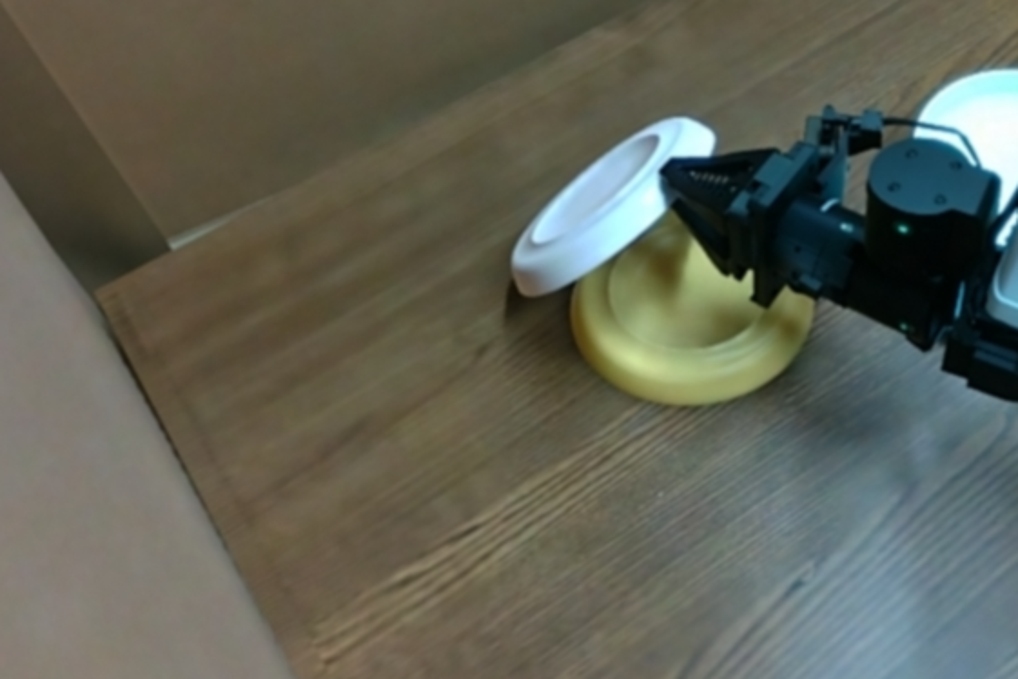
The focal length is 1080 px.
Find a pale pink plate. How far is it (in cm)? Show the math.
Position in the image: (554, 253)
Opposite edges: (515, 282), (702, 127)
Size in the image = sqrt((702 - 515)^2 + (282 - 127)^2) = 243 px
Real size: about 17.3 cm
Distance from the camera = focal length * real size / size in the image = 1080 * 17.3 / 243 = 76.9 cm
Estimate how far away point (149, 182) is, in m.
0.926
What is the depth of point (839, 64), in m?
0.976
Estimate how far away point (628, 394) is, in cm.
77.2
